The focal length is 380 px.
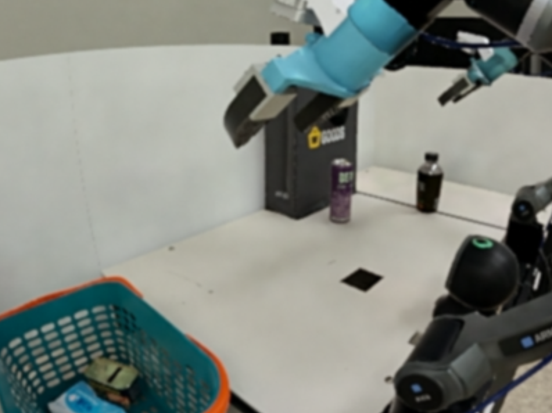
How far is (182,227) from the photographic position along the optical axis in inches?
34.38

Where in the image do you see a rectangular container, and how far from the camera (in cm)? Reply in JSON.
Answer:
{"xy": [108, 376], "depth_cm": 57.8}

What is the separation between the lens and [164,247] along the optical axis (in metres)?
0.85

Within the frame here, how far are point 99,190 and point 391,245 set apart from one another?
25.07 inches

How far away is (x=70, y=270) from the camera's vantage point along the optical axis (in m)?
0.69

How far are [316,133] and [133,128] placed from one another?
0.46 metres

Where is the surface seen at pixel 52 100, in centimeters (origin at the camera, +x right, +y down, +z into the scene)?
(-40.3, -18.7, 58.5)

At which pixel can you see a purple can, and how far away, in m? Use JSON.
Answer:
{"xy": [340, 198], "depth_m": 0.925}

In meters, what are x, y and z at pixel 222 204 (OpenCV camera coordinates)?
(-0.133, -0.005, 0.948)

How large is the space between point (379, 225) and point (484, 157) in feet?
1.73

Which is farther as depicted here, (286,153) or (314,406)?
(286,153)

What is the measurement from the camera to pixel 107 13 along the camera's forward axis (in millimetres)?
1338

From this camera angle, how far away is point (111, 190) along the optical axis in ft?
2.36

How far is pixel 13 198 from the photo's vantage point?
22.51 inches

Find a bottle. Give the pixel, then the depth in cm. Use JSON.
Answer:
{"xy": [426, 193], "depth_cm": 96.3}

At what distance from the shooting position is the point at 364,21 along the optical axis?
0.27 m

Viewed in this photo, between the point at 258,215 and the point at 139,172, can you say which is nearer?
the point at 139,172

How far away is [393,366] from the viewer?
0.49 metres

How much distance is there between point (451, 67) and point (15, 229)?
1.58 meters

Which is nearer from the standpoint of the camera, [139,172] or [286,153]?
[139,172]
